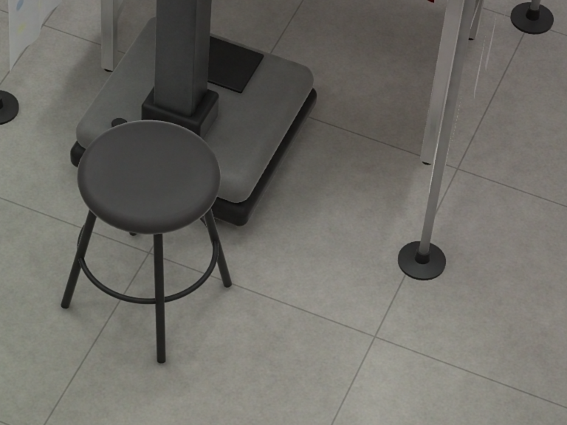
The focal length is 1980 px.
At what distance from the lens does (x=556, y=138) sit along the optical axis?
5237 millimetres

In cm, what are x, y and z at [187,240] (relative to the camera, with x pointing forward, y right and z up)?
(493.2, -23.8, -6.9)

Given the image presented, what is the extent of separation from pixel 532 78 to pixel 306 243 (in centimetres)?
86.8

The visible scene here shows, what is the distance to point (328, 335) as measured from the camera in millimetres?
4769

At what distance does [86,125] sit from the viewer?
4.908 metres

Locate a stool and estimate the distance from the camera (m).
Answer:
[151, 187], 4.420 m

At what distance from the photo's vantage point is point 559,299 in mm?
4886

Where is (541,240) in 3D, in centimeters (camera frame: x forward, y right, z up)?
(500.4, 64.9, -7.2)

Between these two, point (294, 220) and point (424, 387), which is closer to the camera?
point (424, 387)

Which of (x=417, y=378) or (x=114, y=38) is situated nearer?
(x=417, y=378)

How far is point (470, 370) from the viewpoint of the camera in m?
4.729

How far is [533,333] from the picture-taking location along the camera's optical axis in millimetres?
4813

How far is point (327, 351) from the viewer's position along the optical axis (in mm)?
4737

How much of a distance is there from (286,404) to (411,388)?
0.301 m

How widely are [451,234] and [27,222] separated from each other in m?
1.063

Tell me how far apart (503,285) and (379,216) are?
1.195ft

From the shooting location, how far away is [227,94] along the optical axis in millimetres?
5001
